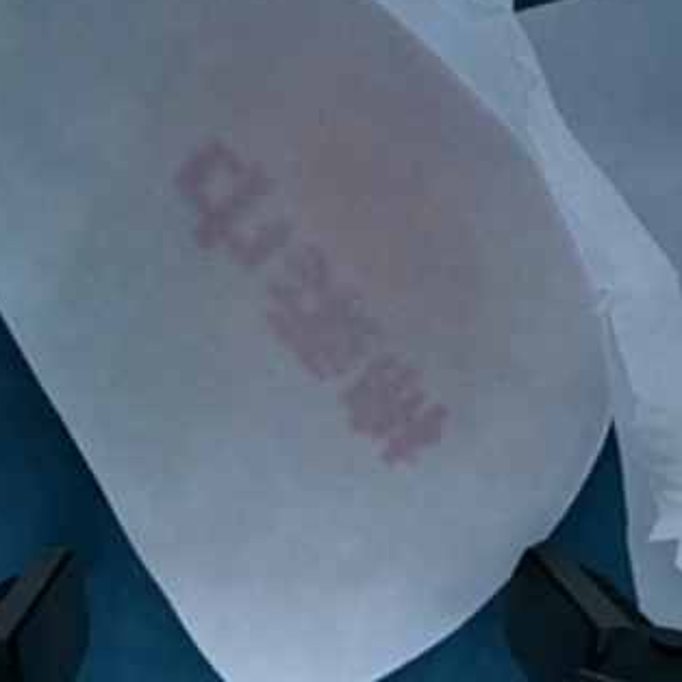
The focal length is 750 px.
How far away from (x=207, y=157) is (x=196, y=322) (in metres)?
0.021

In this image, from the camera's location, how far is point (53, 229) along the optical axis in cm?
9.9

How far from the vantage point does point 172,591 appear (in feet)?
0.413

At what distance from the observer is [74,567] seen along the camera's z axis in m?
0.131

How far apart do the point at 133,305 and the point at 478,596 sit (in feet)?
0.268

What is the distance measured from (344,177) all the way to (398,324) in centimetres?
2.1

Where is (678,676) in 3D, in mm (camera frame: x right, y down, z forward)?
(42, 42, 92)

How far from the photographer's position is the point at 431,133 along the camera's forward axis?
112mm

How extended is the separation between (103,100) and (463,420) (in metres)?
0.066

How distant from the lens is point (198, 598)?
0.123 m

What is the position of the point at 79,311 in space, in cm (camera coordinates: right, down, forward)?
(-3.6, -0.4, 10.2)

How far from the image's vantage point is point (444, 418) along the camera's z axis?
0.115 m

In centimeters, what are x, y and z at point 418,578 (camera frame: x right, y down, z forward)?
(1.3, 4.0, 12.5)

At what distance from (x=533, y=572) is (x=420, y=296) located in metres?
0.055

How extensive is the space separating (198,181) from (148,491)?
0.047 metres

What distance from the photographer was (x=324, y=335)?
106 mm

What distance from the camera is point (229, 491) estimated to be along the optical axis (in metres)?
0.112

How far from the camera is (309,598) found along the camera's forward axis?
0.119m
